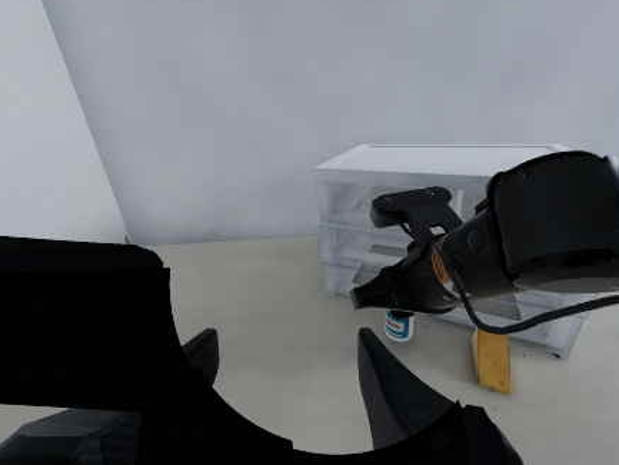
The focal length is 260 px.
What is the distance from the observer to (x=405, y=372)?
0.090 metres

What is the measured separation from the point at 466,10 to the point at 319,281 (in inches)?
24.04

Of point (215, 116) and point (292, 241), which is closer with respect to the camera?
point (215, 116)

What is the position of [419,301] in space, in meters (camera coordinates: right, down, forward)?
(0.108, 0.065, 0.255)

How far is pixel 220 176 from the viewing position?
2.120 ft

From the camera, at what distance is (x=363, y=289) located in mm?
265

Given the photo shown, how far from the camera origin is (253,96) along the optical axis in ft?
1.859

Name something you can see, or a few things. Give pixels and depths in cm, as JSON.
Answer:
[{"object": "yellow block", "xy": [496, 358], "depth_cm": 32.0}]

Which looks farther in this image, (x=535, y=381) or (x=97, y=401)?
(x=535, y=381)

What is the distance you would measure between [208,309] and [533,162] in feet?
1.599

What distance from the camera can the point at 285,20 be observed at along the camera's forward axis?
506 mm

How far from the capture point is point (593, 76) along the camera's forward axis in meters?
0.537

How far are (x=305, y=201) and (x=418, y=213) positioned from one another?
443 mm

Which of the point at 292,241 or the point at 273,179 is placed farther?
the point at 292,241

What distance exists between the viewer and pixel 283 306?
18.55 inches

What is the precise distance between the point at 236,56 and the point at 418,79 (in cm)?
38.7

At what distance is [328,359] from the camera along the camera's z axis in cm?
36.9

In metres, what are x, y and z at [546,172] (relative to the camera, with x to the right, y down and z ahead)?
(0.117, -0.030, 0.124)
